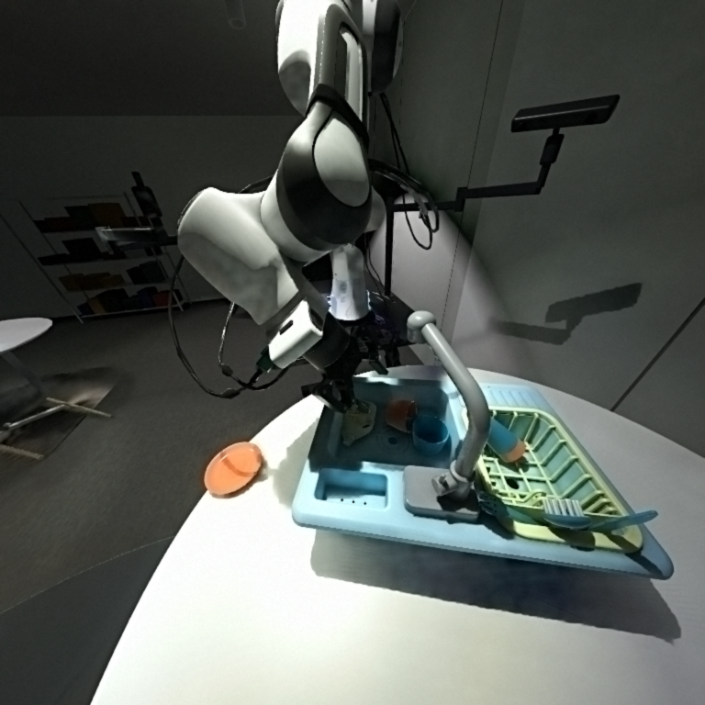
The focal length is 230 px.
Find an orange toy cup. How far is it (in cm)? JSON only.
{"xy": [392, 413], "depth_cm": 40.9}
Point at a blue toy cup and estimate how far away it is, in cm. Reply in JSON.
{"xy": [433, 441], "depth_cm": 40.2}
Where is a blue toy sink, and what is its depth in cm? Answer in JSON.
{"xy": [443, 482], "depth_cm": 23.7}
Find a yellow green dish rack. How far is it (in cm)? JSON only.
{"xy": [531, 531], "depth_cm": 23.6}
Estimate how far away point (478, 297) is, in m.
1.458
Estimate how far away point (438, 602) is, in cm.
26.8
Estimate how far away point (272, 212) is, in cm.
23.9
